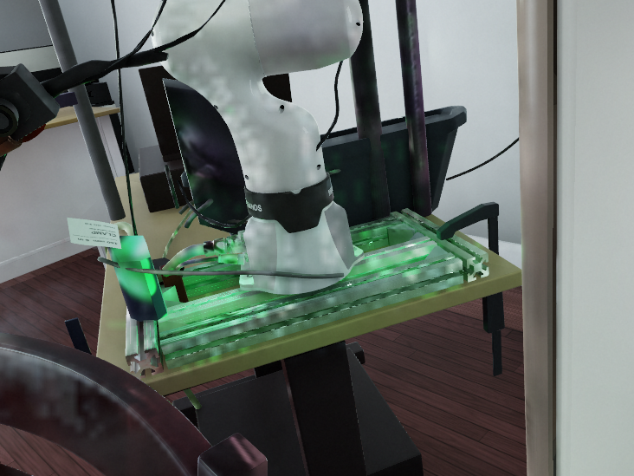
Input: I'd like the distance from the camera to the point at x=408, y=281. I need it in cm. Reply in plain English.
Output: 82.0 cm or so.
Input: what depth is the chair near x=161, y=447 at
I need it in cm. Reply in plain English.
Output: 36.8 cm.
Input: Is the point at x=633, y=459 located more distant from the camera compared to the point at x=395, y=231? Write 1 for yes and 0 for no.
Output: 0
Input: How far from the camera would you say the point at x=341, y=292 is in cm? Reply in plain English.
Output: I'd estimate 80.3 cm.
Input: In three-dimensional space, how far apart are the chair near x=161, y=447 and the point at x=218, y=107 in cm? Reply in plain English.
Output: 47.6 cm or so.
